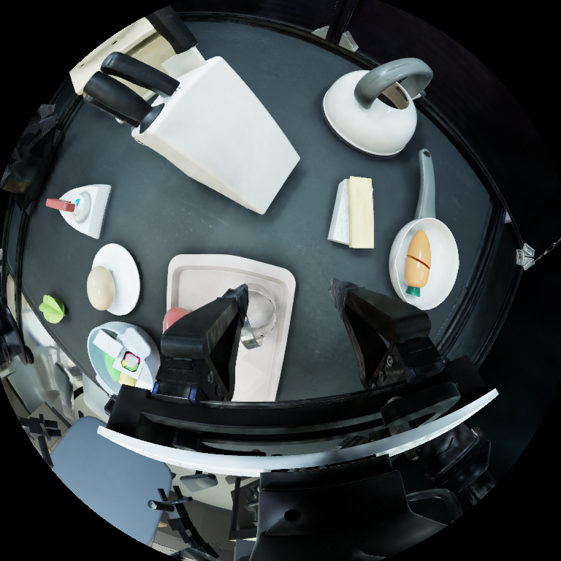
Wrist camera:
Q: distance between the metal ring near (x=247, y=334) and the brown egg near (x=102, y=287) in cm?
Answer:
Straight-line distance, the metal ring near (x=247, y=334) to the brown egg near (x=102, y=287): 20.3 cm.
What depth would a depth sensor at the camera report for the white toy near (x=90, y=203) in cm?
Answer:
The depth of the white toy near (x=90, y=203) is 17.6 cm.
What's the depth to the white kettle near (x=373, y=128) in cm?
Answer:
The distance between the lens and the white kettle near (x=373, y=128) is 15.9 cm.
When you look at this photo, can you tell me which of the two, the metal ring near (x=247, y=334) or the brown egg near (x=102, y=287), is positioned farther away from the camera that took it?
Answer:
Between the metal ring near (x=247, y=334) and the brown egg near (x=102, y=287), the object deeper in the scene is the brown egg.
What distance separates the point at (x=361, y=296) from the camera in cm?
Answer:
The point at (x=361, y=296) sits 10.2 cm from the camera.
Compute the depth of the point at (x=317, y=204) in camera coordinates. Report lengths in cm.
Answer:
From the viewpoint of this photo, the point at (x=317, y=204) is 22.0 cm away.
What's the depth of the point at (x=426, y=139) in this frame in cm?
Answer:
From the lens, the point at (x=426, y=139) is about 20.3 cm away.
